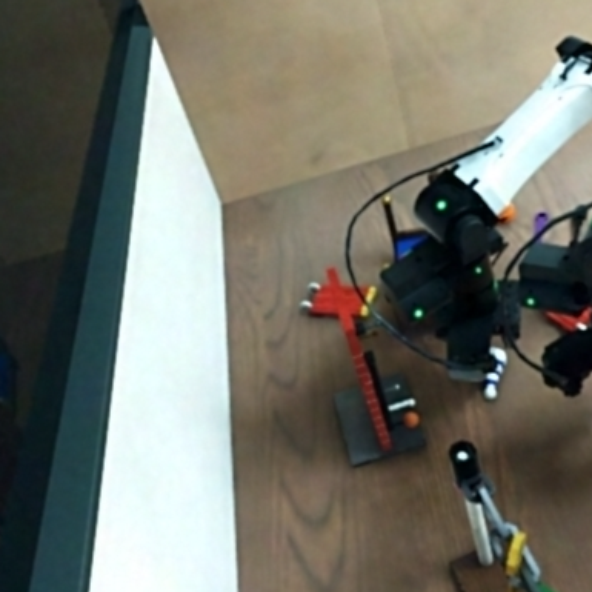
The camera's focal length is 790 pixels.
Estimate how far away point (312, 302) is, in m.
1.31
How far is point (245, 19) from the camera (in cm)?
141.5
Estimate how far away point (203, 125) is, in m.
1.52
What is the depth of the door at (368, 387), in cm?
104.1
